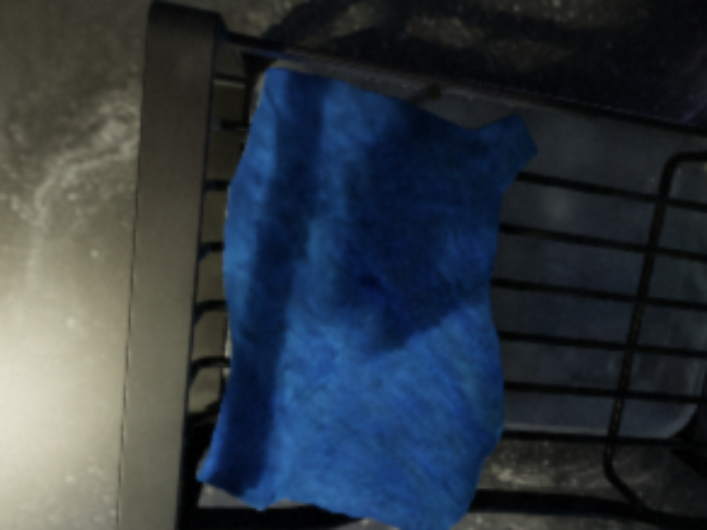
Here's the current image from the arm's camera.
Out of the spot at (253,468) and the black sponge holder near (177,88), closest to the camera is the black sponge holder near (177,88).
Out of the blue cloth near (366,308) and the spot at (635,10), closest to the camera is the blue cloth near (366,308).
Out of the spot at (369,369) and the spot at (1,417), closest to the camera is the spot at (369,369).
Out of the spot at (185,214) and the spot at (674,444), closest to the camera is the spot at (185,214).
